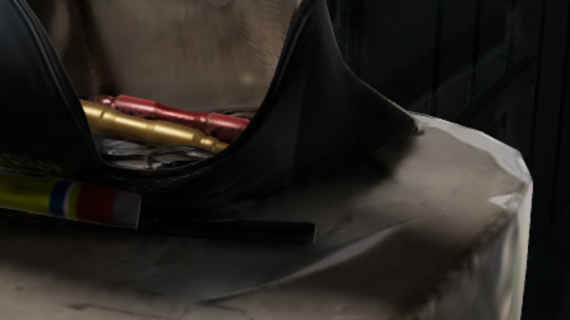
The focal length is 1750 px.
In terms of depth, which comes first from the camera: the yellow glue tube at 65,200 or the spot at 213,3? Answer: the yellow glue tube at 65,200
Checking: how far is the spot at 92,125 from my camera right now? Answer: 67.1 cm
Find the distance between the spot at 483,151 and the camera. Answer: 68.4 cm
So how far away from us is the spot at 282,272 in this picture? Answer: 57.6 cm
